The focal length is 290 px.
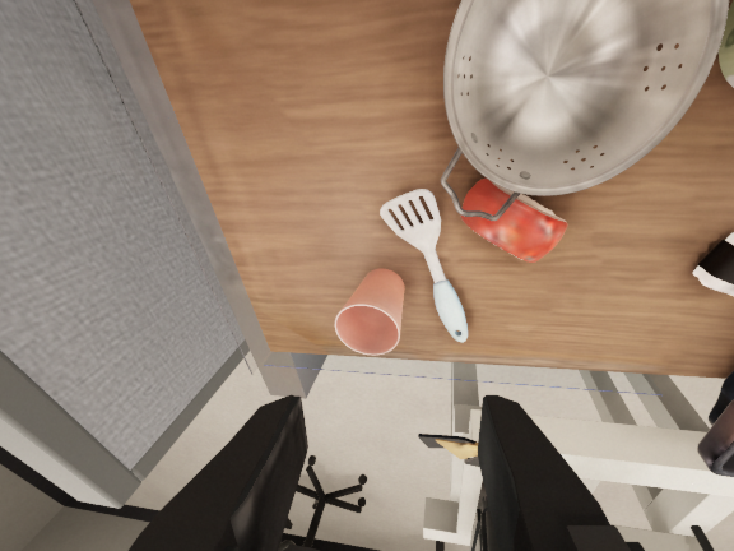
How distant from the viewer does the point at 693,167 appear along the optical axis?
0.423ft

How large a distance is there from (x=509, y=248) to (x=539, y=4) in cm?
10.7

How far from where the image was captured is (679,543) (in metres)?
0.340

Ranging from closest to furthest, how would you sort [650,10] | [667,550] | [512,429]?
1. [512,429]
2. [650,10]
3. [667,550]

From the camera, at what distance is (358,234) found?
0.673 feet

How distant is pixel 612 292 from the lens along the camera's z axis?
0.573ft

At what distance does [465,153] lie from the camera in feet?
0.411

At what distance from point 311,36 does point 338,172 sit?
2.67 inches

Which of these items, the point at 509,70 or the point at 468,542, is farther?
the point at 468,542

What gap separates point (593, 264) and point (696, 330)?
9.6cm

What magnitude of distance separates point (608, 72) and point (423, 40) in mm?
87

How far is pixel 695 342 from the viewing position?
0.576ft

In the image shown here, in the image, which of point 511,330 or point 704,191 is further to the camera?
point 511,330

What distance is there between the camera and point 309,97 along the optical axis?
0.553 feet

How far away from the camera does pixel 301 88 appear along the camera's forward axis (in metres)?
0.167

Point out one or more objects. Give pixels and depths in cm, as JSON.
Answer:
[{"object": "pink cup", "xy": [375, 313], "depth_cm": 22.2}, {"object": "spatula", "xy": [446, 296], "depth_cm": 20.0}, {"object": "silver bowl", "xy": [553, 82], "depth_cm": 12.5}]

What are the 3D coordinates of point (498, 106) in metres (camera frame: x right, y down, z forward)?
(0.067, -0.084, 0.134)

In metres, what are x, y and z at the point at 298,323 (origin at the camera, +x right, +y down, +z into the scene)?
(-0.058, 0.043, 0.269)
